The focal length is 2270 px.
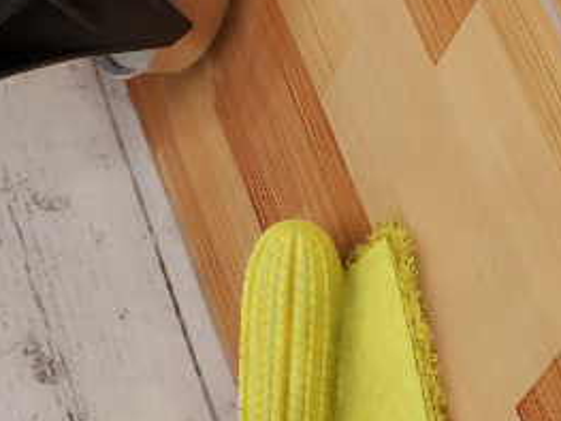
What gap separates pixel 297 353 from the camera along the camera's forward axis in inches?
28.98

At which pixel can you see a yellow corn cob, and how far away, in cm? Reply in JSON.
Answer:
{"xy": [274, 310], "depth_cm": 73.4}

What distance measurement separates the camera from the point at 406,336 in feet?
2.352

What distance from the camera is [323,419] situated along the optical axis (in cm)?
74.7

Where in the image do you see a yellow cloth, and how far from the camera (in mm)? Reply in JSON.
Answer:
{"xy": [402, 413], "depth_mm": 717}

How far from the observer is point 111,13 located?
78.5 centimetres

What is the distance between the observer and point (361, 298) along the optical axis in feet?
2.420
